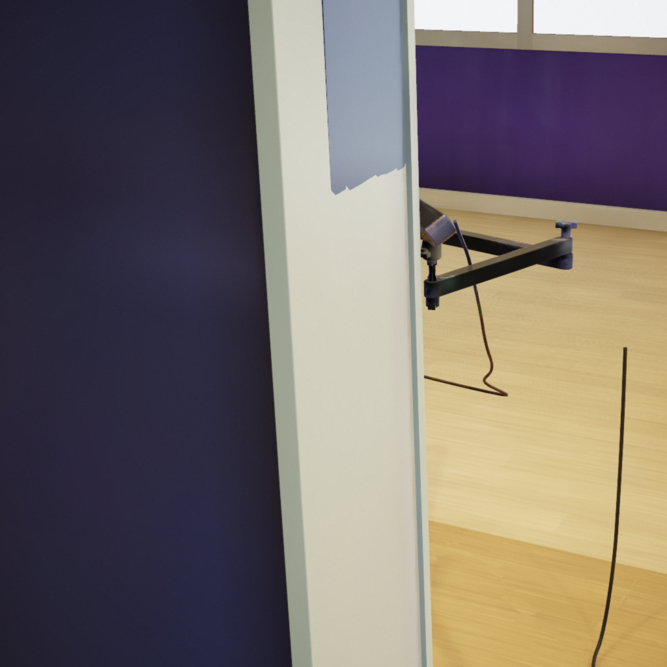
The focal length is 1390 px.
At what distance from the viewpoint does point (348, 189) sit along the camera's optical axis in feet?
3.30

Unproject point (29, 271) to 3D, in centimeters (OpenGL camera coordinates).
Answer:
(-25.5, 5.2, -116.2)

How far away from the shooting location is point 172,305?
1.09 m

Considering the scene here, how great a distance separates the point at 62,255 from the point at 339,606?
0.36 m

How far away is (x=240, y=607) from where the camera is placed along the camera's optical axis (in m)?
1.16

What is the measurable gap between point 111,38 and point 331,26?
18.7 centimetres

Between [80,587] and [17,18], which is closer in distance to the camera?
[17,18]

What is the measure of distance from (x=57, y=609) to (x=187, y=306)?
0.37 metres

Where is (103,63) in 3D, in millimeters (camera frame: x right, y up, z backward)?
(-175, 205, -1052)

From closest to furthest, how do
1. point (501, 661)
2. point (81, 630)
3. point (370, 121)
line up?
point (370, 121) < point (81, 630) < point (501, 661)

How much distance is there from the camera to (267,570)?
1.13 m

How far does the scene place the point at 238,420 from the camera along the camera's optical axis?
109.6cm

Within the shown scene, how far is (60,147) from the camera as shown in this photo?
1.10m

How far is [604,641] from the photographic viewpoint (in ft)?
9.88

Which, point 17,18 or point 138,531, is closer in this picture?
point 17,18

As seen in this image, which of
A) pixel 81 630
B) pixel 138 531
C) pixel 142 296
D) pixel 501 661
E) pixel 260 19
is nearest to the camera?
pixel 260 19

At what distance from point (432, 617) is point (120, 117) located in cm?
225.7

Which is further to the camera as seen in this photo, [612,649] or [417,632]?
[612,649]

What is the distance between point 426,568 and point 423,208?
65.2cm

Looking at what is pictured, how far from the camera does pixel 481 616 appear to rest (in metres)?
3.13

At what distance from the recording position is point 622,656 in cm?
295.7

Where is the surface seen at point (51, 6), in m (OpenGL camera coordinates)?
(-0.216, 0.251, -1.060)

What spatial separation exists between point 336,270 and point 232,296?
97mm
